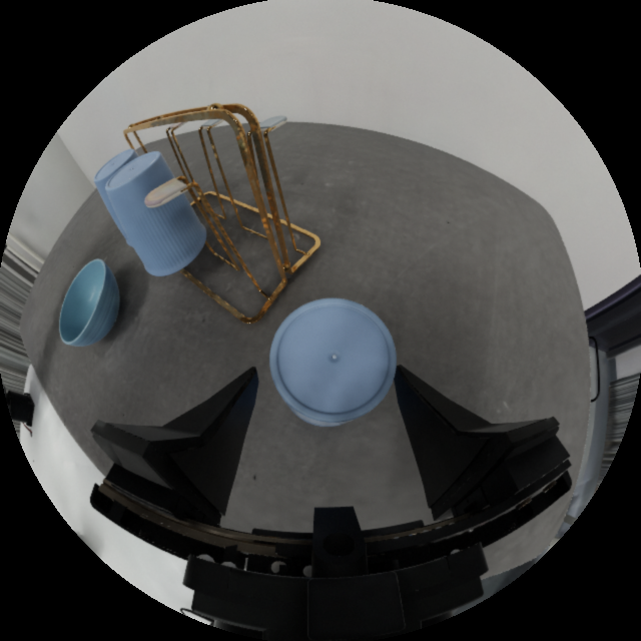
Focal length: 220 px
Query: Could you check if the gold wire cup rack at pixel (247,155) is closer to the camera than 20 centimetres? Yes or no?
Result: yes
Query: What distance separates the blue bowl at pixel (94,319) from the camera? Say it as you would aloud.
Result: sixteen centimetres
Query: Of the spot at (373,179) and the spot at (372,289), which lies nearer to the camera?
Result: the spot at (372,289)
Query: How distant is the spot at (372,289) from the blue bowl at pixel (94,319)? Say it as you would aloud.
Result: thirty-two centimetres
